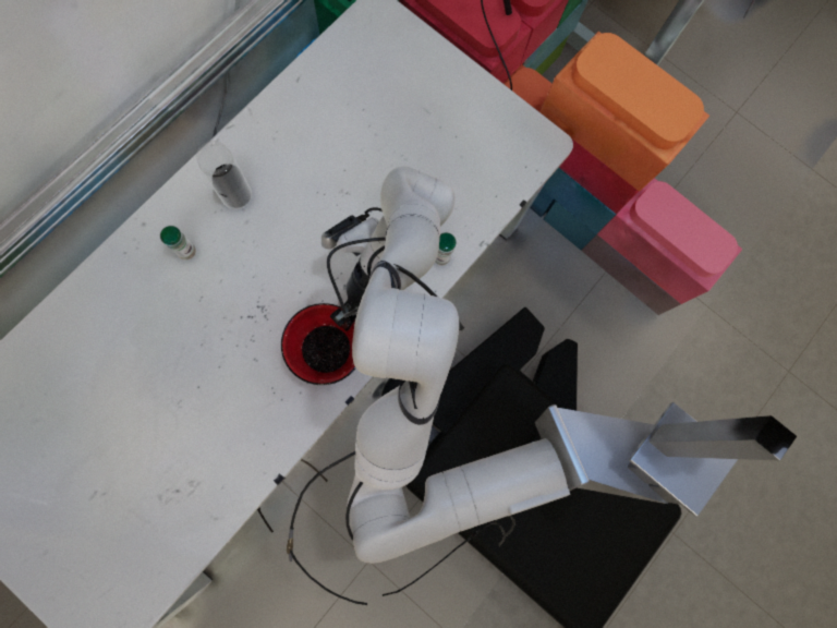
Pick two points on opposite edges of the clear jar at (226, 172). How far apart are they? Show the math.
Real size ~ 6.5 cm
Opposite edges: (210, 184), (238, 165)
Apparent size = sqrt((238 - 210)**2 + (184 - 165)**2) = 34 px
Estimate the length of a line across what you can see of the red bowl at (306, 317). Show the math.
Real size ~ 15.4 cm
Opposite edges: (317, 304), (319, 384)
Apparent size = sqrt((319 - 317)**2 + (384 - 304)**2) = 80 px
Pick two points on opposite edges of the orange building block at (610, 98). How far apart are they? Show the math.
Real size ~ 30.6 cm
Opposite edges: (566, 63), (678, 151)
Apparent size = sqrt((678 - 566)**2 + (151 - 63)**2) = 142 px
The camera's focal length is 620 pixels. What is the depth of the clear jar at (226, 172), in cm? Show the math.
Distance from the camera = focal length * real size / apparent size = 620 * 6.5 / 34 = 118.5 cm
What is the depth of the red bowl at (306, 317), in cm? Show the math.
Distance from the camera = focal length * real size / apparent size = 620 * 15.4 / 80 = 119.3 cm
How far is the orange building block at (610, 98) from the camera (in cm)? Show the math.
Distance from the camera = focal length * real size / apparent size = 620 * 30.6 / 142 = 133.6 cm
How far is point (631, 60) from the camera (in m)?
1.297
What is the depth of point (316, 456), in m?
1.714
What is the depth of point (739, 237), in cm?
191.5
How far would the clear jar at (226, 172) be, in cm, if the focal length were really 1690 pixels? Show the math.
Distance from the camera = focal length * real size / apparent size = 1690 * 6.5 / 34 = 323.1 cm
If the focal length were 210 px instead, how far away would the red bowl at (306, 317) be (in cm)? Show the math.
Distance from the camera = focal length * real size / apparent size = 210 * 15.4 / 80 = 40.4 cm
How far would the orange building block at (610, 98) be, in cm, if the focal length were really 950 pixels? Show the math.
Distance from the camera = focal length * real size / apparent size = 950 * 30.6 / 142 = 204.7 cm
